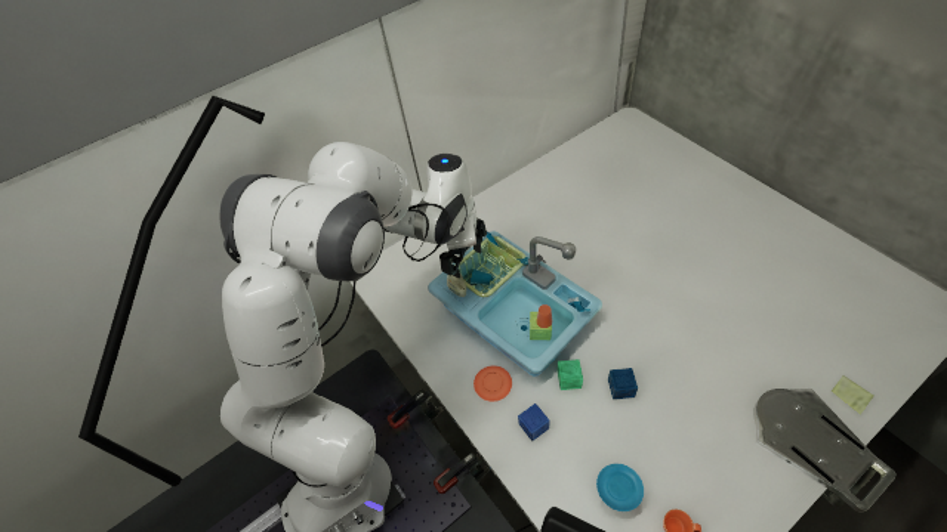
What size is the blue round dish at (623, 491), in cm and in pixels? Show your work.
Physical span ≈ 9.8 cm
Edges: (596, 487), (643, 487)
Span in pixels = 643 - 596 = 47 px
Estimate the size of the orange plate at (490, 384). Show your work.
Physical span ≈ 9.4 cm
Edges: (479, 397), (505, 371)
Span in pixels = √((505 - 479)² + (397 - 371)²) = 37 px
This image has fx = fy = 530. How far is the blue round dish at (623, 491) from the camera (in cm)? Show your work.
Depth = focal length · physical span / span in pixels = 530 · 9.8 / 47 = 110.5 cm
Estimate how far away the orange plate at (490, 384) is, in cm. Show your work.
Depth = focal length · physical span / span in pixels = 530 · 9.4 / 37 = 134.6 cm
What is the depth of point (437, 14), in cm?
123.6
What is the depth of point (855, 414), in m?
1.21
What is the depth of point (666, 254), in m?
1.53
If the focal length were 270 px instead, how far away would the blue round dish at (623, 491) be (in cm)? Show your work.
Depth = focal length · physical span / span in pixels = 270 · 9.8 / 47 = 56.3 cm
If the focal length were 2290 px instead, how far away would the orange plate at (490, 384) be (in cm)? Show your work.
Depth = focal length · physical span / span in pixels = 2290 · 9.4 / 37 = 581.8 cm
